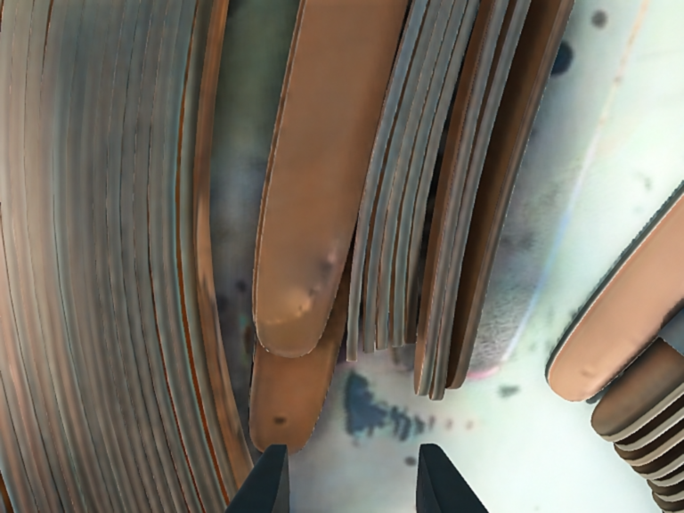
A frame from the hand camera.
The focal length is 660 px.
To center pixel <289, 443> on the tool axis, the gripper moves 2 cm left and 4 cm down.
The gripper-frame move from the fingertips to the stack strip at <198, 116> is 3 cm left, 5 cm up and 6 cm forward.
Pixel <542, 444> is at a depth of 19 cm.
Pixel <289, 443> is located 7 cm from the end effector's fingertips.
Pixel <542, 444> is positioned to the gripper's right.
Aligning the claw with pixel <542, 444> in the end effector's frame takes 5 cm right and 5 cm down.
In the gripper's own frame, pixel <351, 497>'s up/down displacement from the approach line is 7 cm down.
